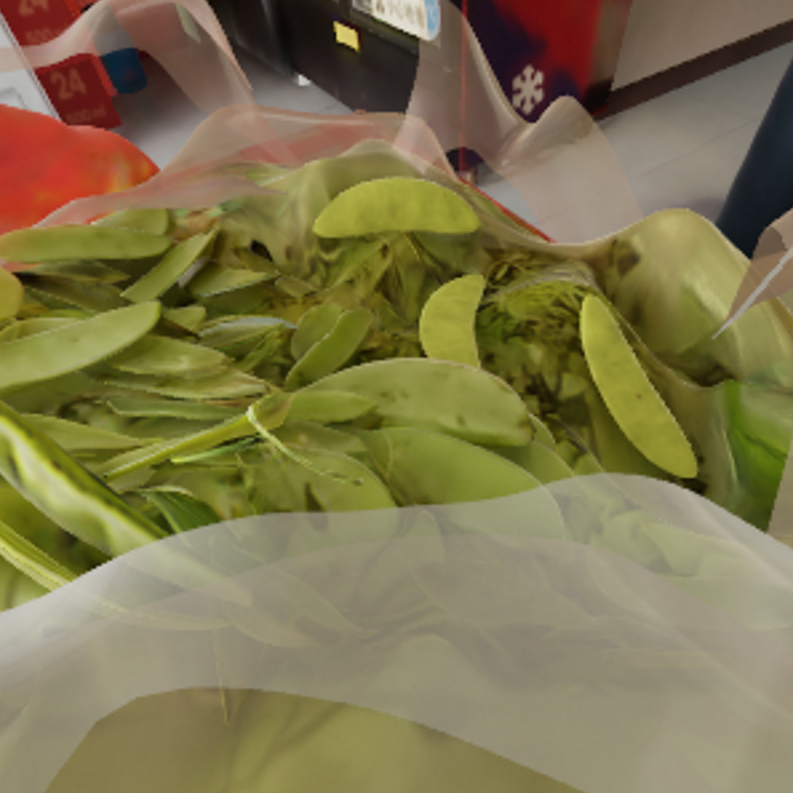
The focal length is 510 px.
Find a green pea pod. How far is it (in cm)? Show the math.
Location: (457, 316)
Edges: (419, 317), (475, 321)
Span in the image = √((475 - 419)² + (321 - 317)²) = 56 px
Actual span ≈ 2.4 cm
Distance from the camera = focal length · actual span / span in the image = 510 · 2.4 / 56 = 21.9 cm
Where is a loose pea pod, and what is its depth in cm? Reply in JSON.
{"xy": [62, 244], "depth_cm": 20.3}
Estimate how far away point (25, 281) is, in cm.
18.2
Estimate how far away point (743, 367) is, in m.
0.238
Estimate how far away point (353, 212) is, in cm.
24.2
